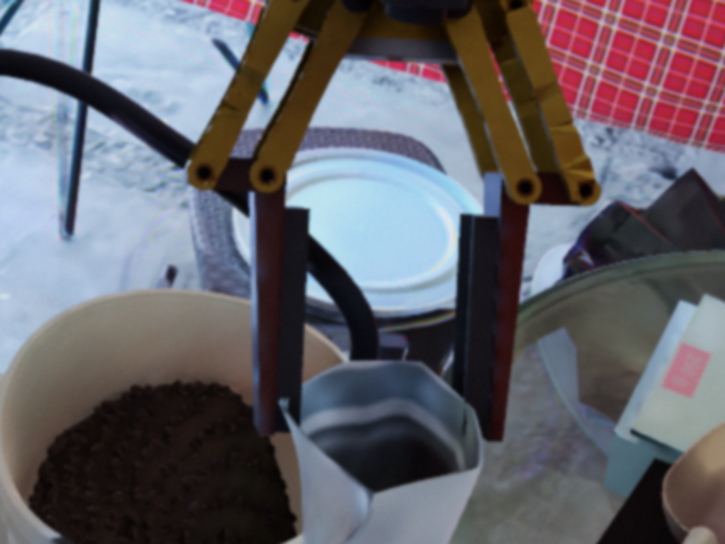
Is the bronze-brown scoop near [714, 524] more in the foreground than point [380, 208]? yes
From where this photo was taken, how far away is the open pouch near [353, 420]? It's 469 mm away.
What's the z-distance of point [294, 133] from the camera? Approximately 431 mm.
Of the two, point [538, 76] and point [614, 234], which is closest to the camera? Point [538, 76] is closer.
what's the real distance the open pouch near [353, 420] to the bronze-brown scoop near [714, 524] Around 372 mm.
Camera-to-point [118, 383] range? I'd say 1019 mm.
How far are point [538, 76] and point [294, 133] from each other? My estimate is 75 mm.
